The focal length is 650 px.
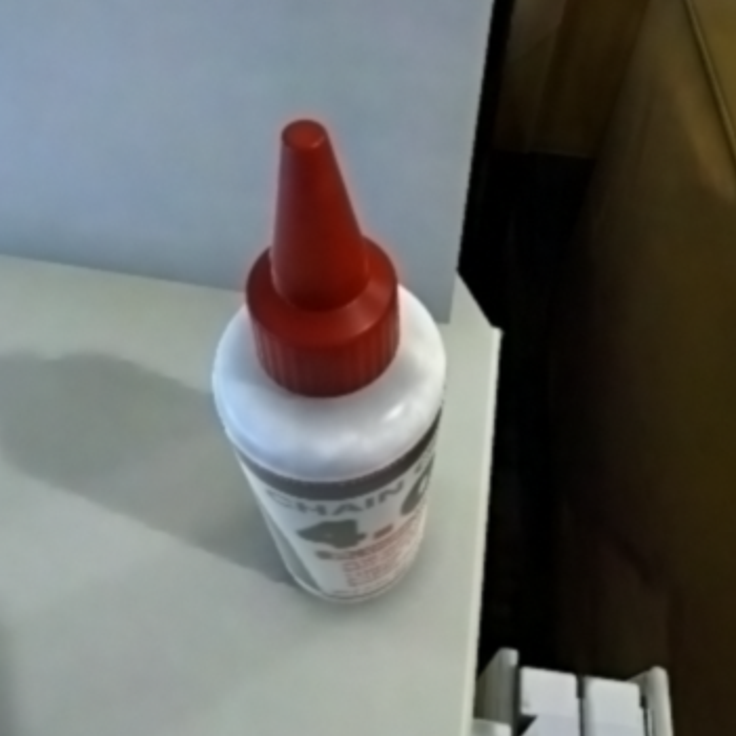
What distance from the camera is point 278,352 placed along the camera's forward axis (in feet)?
0.322

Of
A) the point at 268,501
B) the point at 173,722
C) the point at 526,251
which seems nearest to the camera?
the point at 268,501

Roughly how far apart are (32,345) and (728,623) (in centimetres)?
41.0

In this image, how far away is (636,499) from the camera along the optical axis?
589 millimetres

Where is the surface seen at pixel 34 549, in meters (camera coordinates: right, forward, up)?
(-0.092, 0.207, -0.048)

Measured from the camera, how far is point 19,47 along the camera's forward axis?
167 millimetres

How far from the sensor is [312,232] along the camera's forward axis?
8.2 centimetres

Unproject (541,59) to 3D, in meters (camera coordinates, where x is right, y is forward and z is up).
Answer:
(0.209, 0.713, 0.370)

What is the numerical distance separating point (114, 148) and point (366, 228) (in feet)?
0.255

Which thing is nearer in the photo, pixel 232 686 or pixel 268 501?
pixel 268 501

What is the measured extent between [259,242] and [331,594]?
10.9 centimetres

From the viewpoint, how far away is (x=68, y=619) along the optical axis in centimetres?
19.8

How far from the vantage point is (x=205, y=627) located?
0.640ft

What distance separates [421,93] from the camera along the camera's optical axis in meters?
0.151

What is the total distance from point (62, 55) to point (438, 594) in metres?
0.177

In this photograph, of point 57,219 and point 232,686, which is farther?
point 57,219

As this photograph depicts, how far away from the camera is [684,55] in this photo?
506 mm
